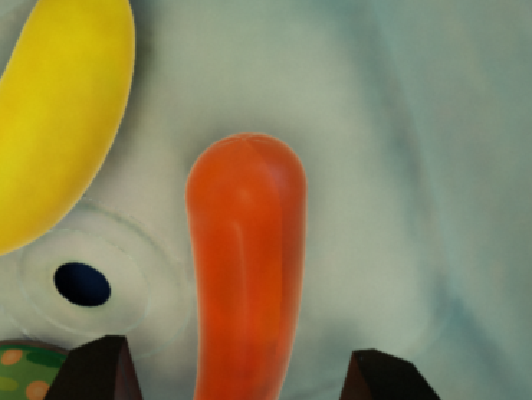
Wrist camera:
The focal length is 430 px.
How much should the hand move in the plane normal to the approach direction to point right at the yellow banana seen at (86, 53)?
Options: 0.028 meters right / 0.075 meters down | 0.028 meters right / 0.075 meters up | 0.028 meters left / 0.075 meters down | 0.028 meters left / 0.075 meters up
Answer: 0.028 meters left / 0.075 meters up
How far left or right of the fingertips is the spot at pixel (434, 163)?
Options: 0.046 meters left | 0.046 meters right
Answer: 0.046 meters right
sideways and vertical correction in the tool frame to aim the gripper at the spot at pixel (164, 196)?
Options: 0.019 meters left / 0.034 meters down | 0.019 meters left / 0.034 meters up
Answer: 0.019 meters left / 0.034 meters up
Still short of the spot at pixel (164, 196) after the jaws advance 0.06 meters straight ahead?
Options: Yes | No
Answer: No
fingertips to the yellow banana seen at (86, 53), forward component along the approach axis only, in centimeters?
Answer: 0.6 centimeters
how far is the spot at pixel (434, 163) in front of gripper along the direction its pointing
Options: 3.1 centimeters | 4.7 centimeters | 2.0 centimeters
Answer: 2.0 centimeters
